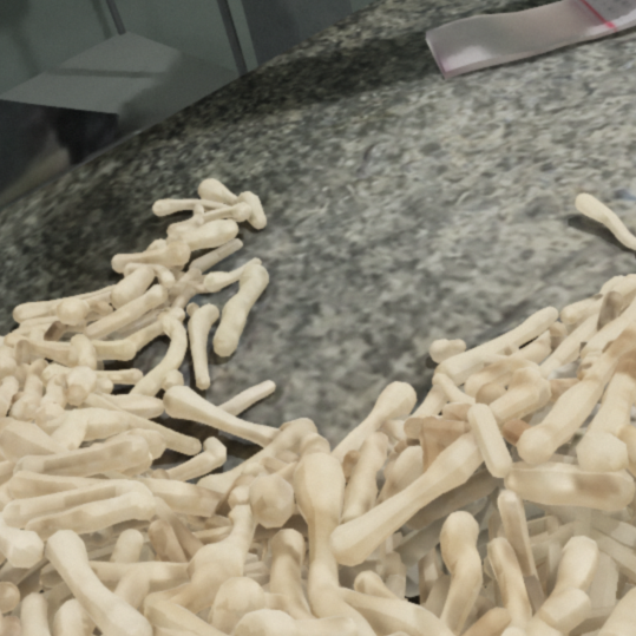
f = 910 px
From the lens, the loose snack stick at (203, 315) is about 62 cm away.
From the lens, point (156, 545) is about 38 cm away.
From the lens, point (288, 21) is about 107 cm away.
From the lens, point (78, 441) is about 49 cm away.
